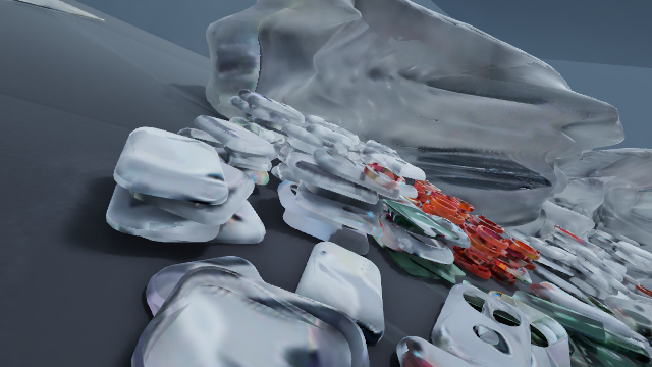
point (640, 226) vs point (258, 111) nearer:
point (258, 111)
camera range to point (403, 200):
0.241 m
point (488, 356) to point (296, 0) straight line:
0.290 m
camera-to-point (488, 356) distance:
0.109 m
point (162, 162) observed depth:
0.100 m
